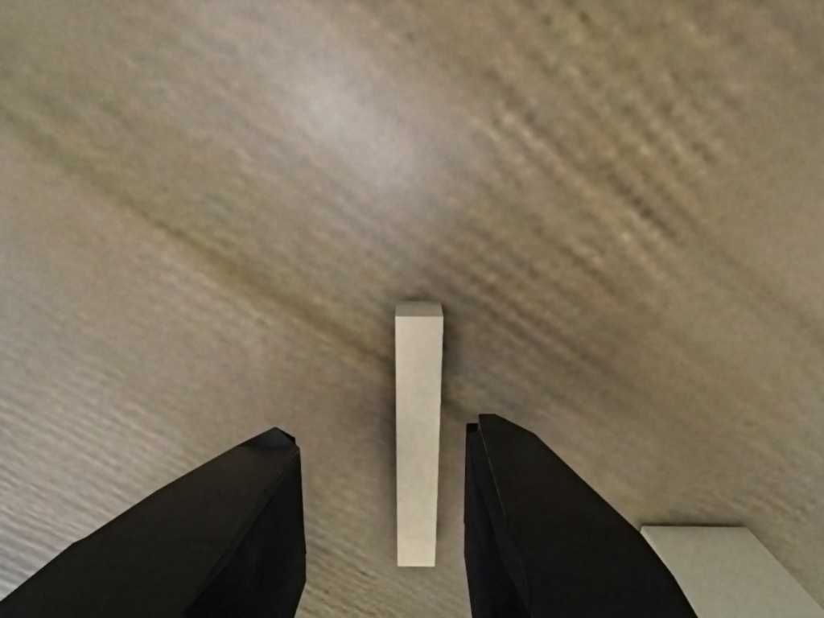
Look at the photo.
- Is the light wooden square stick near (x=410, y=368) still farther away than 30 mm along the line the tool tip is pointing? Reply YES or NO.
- NO
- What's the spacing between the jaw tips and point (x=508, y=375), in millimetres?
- 40 mm
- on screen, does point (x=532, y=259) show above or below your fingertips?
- above
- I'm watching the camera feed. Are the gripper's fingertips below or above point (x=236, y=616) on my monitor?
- above
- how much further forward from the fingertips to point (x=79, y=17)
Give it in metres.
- 0.014 m
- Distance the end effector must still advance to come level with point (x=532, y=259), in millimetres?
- 21 mm
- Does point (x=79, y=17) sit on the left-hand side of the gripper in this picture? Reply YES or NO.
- YES
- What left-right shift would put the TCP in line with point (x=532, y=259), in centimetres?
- right: 3.0 cm
